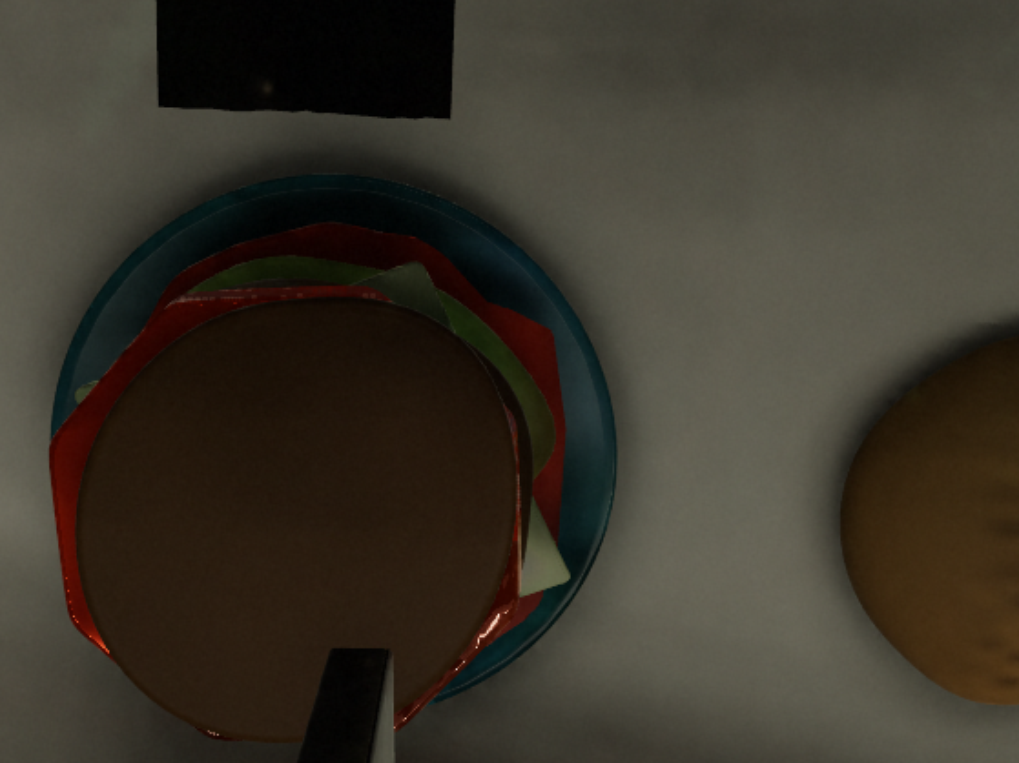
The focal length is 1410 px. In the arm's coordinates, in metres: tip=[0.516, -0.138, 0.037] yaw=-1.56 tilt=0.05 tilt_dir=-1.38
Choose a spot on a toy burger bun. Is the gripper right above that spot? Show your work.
Toy burger bun: at (1008, 490)
Going straight down, the gripper lands at: (639, 467)
Error right in the image ≈ 0.059 m
Error up in the image ≈ 0.001 m
Image right, in the arm's axes = (cos(yaw), sin(yaw)) = (cos(-1.56), sin(-1.56)) = (0.011, -1.000)
Image up, in the arm's axes = (-sin(yaw), cos(yaw)) = (1.000, 0.011)
Move = error right × image right + error up × image up = 0.059 × (0.011, -1.000) + 0.001 × (1.000, 0.011) = (0.002, -0.059) m
New position = tip + move = (0.516, -0.138) + (0.002, -0.059) = (0.518, -0.197) m
Distance to move = √(0.002² + (-0.059)²) = 0.059 m
Lined up (within 0.02 m)? 0.059 ≥ 0.02, so no
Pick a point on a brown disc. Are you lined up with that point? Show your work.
Brown disc: at (356, 447)
Going straight down, the gripper lands at: (639, 467)
Error right in the image ≈ -0.049 m
Error up in the image ≈ 0.022 m
Image right, in the arm's axes = (cos(yaw), sin(yaw)) = (cos(-1.56), sin(-1.56)) = (0.011, -1.000)
Image up, in the arm's axes = (-sin(yaw), cos(yaw)) = (1.000, 0.011)
Move = error right × image right + error up × image up = -0.049 × (0.011, -1.000) + 0.022 × (1.000, 0.011) = (0.021, 0.049) m
New position = tip + move = (0.516, -0.138) + (0.021, 0.049) = (0.537, -0.089) m
Distance to move = √(0.021² + 0.049²) = 0.053 m
Lined up (within 0.02 m)? 0.053 ≥ 0.02, so no
